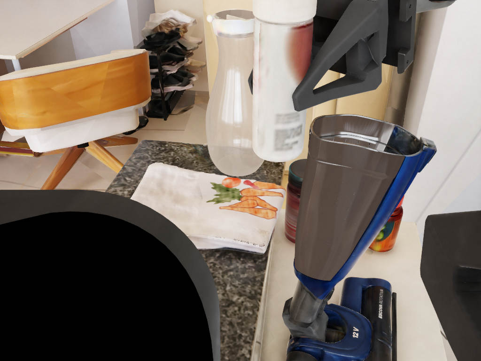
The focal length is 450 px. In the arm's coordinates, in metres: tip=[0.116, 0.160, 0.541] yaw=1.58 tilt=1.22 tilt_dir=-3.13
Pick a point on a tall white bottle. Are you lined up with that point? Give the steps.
Tall white bottle: pixel (285, 45)
Spot straight below the gripper: below the image
Offset right in the image: about 0.032 m
Offset up in the image: about 0.202 m
Image right, in the arm's axes = (cos(yaw), sin(yaw)) = (cos(1.58), sin(1.58)) = (-0.009, 1.000)
Image up, in the arm's axes = (-sin(yaw), cos(yaw)) = (-1.000, -0.009)
Move = offset right * image right + offset up * image up = 0.032 * (-0.009, 1.000) + 0.202 * (-1.000, -0.009) = (-0.202, 0.030) m
Goal = tip + move = (0.116, 0.160) + (-0.202, 0.030) = (-0.086, 0.190) m
Distance to move = sqrt((-0.202)^2 + 0.030^2) = 0.204 m
Lined up (within 0.02 m)? 0.204 >= 0.02, so no
